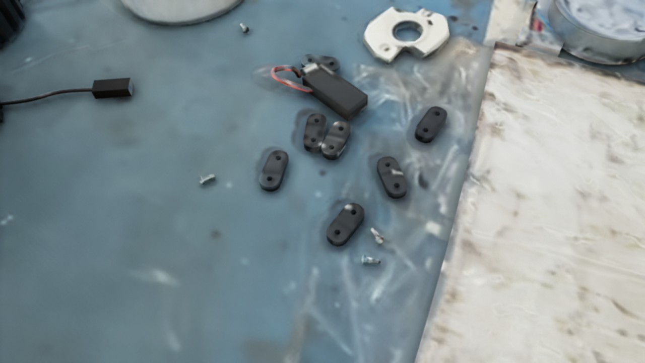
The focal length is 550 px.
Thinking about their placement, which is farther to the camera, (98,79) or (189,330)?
(98,79)

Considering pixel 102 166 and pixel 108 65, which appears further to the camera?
pixel 108 65

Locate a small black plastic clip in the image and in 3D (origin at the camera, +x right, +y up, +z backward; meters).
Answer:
[276,165], at (-0.021, 0.008, -0.257)

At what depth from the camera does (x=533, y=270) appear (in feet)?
0.731

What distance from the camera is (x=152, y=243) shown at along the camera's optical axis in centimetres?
24.2

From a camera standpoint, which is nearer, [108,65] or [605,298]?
[605,298]

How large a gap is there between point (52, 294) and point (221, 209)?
78 mm

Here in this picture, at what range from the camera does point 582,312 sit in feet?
0.697

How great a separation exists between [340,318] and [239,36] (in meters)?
0.174

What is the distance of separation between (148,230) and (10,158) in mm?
87

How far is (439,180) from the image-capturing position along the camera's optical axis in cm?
25.3

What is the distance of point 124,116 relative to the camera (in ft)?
0.931

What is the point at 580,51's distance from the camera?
0.286 metres

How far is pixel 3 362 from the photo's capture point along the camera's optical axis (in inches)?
8.50

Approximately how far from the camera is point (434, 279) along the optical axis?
0.744 feet

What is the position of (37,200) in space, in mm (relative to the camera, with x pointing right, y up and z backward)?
(-133, -9, -257)

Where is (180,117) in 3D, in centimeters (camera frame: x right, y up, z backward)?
(-7.2, 3.2, -28.1)

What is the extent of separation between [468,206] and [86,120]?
0.193 metres

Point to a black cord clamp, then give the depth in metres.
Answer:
(429, 126), 0.265 metres

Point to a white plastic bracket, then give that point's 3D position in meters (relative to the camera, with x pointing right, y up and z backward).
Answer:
[433, 42], at (0.059, 0.075, -0.297)
